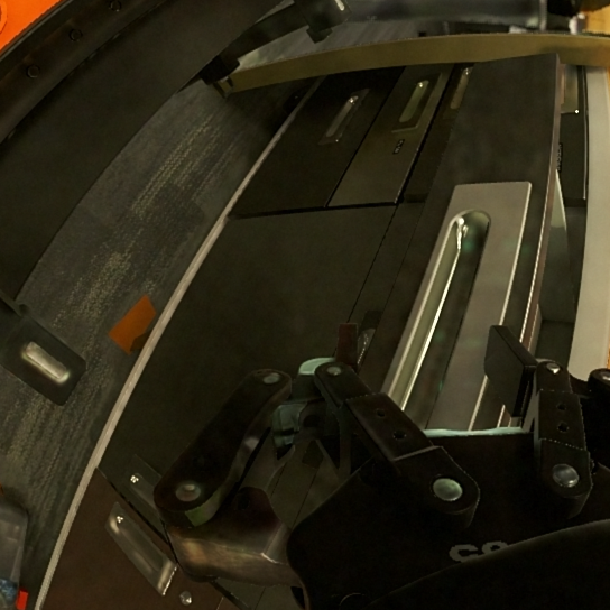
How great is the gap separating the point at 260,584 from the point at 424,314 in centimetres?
17.6

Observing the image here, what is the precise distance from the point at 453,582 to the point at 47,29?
0.606 ft

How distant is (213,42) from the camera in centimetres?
19.1

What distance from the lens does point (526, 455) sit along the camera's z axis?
0.267ft

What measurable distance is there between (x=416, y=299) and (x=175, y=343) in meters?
0.592

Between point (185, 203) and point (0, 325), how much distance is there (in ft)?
3.119

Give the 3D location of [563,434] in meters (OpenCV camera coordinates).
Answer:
(0.058, 0.029, 0.078)

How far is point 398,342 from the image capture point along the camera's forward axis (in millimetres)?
222

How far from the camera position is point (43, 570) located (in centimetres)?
72.4

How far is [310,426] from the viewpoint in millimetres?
117

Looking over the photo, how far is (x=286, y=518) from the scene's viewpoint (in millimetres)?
417

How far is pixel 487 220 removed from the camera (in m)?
0.231

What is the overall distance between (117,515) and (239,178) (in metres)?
0.880

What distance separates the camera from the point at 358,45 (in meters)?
0.720

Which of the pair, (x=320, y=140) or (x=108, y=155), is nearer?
(x=108, y=155)

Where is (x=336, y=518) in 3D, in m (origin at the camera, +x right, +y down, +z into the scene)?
(0.005, 0.039, 0.069)

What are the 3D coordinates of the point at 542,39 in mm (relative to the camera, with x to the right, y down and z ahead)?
(388, -452, 518)

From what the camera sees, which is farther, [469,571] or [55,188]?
[55,188]

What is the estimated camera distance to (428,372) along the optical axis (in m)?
0.213

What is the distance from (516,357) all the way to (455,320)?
0.094 m

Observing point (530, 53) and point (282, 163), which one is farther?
point (282, 163)

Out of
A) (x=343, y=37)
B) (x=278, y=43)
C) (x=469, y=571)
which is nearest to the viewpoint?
(x=469, y=571)

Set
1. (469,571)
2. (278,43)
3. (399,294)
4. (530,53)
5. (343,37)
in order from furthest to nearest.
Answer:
(278,43), (343,37), (530,53), (399,294), (469,571)
